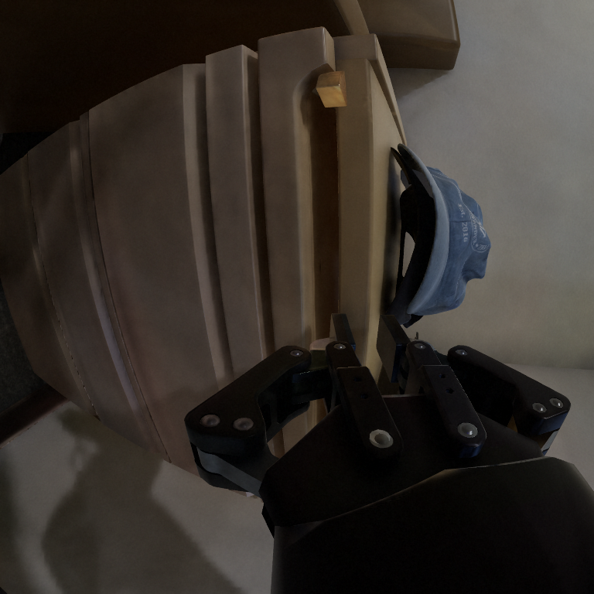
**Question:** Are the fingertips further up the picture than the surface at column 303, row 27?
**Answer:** No.

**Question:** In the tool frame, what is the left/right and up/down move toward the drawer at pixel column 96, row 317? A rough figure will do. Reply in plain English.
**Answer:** The sideways and vertical offset from the gripper's axis to the drawer at pixel column 96, row 317 is 24 cm to the left and 3 cm down.

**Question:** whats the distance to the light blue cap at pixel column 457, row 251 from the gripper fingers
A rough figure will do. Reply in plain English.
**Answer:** I estimate 16 cm.

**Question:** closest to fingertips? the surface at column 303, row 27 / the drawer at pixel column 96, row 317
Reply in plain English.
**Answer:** The nearer one: the drawer at pixel column 96, row 317.

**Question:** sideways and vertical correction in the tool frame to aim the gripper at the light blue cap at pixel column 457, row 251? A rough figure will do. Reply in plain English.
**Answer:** Go 11 cm to the right and 3 cm up.

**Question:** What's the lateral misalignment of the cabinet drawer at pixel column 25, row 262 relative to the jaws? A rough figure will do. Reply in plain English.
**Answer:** 42 cm to the left.

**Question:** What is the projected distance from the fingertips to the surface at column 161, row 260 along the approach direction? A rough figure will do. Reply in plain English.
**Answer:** 4 cm forward.

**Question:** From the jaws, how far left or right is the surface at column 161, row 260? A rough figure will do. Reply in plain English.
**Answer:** Something like 13 cm to the left.

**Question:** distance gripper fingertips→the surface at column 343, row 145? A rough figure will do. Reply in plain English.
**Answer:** I estimate 10 cm.

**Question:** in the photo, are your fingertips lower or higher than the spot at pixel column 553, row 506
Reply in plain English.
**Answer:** In the photo, the fingertips appear higher than the spot at pixel column 553, row 506.

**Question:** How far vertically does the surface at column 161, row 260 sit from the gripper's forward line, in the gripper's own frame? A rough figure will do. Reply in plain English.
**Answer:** Move 3 cm up.

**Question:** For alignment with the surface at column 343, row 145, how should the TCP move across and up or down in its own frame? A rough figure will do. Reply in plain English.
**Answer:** The alignment correction needed for the surface at column 343, row 145 in gripper coordinates is 1 cm to the left and 10 cm up.

